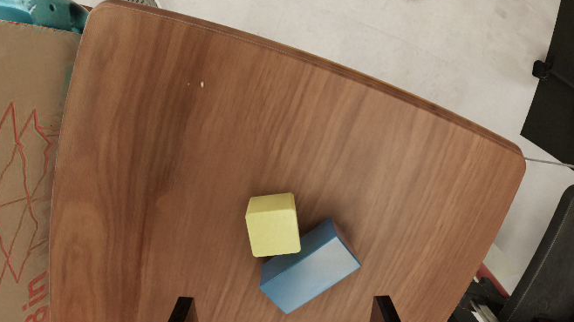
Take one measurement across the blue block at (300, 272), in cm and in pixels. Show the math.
Real span ≈ 6.3 cm
Edges: (268, 296), (348, 239)
Apparent span = √((348 - 268)² + (296 - 239)²) = 98 px
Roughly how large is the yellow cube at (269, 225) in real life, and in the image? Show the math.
Real span ≈ 2.9 cm
Edges: (247, 228), (297, 222)
Apparent span = √((297 - 247)² + (228 - 222)²) = 50 px
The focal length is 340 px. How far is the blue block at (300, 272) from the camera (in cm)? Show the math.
Distance from the camera = focal length · real span / apparent span = 340 · 6.3 / 98 = 21.9 cm
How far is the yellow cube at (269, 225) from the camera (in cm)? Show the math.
Distance from the camera = focal length · real span / apparent span = 340 · 2.9 / 50 = 19.7 cm
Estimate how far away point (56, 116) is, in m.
0.221
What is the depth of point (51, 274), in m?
0.243
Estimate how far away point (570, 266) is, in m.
0.253
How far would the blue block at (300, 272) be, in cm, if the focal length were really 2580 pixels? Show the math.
Distance from the camera = focal length · real span / apparent span = 2580 · 6.3 / 98 = 165.9 cm
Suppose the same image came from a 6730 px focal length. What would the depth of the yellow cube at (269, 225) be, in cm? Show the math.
Distance from the camera = focal length · real span / apparent span = 6730 · 2.9 / 50 = 390.3 cm
